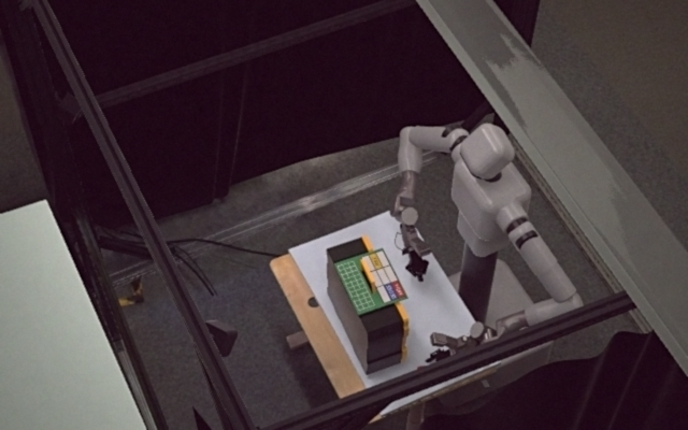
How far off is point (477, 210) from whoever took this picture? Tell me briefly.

4.21 metres.

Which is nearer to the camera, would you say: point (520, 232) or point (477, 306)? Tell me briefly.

Pretty sure it's point (520, 232).

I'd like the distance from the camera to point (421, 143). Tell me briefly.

Somewhere near 4.54 metres.

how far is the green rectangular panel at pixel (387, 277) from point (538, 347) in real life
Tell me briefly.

Estimated: 0.95 metres.

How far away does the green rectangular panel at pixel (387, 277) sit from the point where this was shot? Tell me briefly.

Estimated at 4.31 metres.

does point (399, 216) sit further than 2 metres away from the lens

Yes.

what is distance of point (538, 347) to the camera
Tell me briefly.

It's roughly 4.94 metres from the lens.

